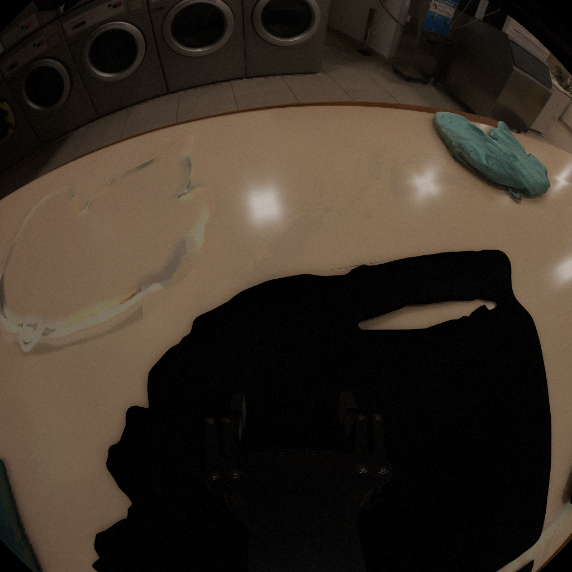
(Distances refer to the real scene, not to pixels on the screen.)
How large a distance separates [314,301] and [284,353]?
0.057 metres

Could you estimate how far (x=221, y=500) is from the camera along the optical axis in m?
0.099

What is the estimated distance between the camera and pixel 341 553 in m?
0.059

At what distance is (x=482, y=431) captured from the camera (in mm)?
197

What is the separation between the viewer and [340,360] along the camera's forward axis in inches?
9.04

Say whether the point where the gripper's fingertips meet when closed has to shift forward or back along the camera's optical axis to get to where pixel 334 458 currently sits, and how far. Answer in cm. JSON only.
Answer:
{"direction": "back", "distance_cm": 5.7}

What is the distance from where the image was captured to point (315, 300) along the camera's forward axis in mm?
249

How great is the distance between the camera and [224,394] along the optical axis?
215mm

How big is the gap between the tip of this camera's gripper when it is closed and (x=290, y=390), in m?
0.054

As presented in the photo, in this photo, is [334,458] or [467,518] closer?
[334,458]

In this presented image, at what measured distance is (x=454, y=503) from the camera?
16.6 cm

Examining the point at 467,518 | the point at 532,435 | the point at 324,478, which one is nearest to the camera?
the point at 324,478

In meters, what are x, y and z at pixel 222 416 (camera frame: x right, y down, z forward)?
(-0.056, 0.114, 0.207)

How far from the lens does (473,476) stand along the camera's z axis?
0.175 metres

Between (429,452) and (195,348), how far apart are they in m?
0.250

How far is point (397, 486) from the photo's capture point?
0.591 feet

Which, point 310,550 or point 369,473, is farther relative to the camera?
point 369,473

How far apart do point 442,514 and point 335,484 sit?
0.698 feet

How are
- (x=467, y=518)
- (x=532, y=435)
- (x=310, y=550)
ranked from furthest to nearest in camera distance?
(x=532, y=435) → (x=467, y=518) → (x=310, y=550)

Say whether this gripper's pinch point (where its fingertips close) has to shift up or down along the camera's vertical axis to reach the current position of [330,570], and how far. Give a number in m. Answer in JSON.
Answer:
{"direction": "down", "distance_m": 0.020}

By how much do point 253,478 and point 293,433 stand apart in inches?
4.55

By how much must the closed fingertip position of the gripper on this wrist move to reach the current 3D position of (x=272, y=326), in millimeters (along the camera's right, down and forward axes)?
(-17, -43, 76)

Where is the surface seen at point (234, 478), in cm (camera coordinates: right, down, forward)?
(-2.3, 8.8, 9.6)

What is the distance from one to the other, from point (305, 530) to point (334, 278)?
214 millimetres

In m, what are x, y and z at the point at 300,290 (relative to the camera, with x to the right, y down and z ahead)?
(0.014, 0.004, 0.251)

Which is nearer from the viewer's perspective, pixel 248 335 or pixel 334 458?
pixel 334 458

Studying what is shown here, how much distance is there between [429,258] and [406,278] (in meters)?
0.047
